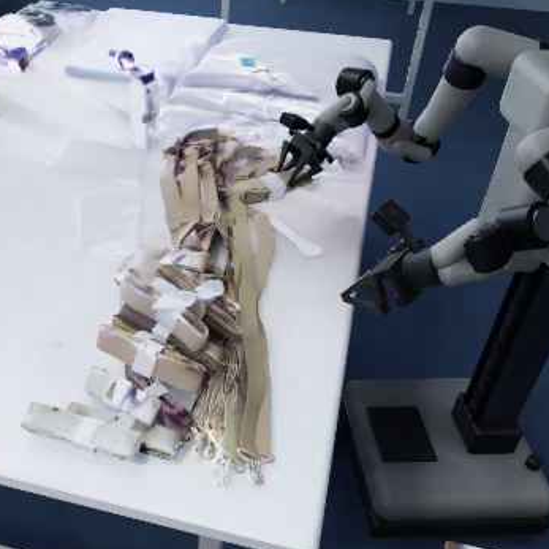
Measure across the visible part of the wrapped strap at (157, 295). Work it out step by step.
True size ≈ 18.2 cm
Edges: (125, 272), (208, 333)
Size in the image = √((208 − 125)² + (333 − 272)²) = 103 px
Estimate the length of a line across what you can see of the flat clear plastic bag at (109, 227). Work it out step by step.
True size ≈ 15.2 cm
Edges: (77, 227), (142, 227)
Size in the image = 142 − 77 = 65 px
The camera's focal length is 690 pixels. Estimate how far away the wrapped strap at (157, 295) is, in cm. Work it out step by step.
Distance from the camera = focal length × true size / size in the image = 690 × 18.2 / 103 = 121.9 cm
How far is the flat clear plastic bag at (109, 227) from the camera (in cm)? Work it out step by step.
Distance from the camera = focal length × true size / size in the image = 690 × 15.2 / 65 = 161.4 cm
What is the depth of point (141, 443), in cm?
110.2
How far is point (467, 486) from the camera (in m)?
1.80
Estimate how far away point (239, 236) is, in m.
1.57
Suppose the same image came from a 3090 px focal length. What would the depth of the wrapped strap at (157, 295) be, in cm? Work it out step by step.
Distance from the camera = focal length × true size / size in the image = 3090 × 18.2 / 103 = 546.0 cm
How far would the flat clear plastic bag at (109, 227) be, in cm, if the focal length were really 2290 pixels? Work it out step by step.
Distance from the camera = focal length × true size / size in the image = 2290 × 15.2 / 65 = 535.5 cm
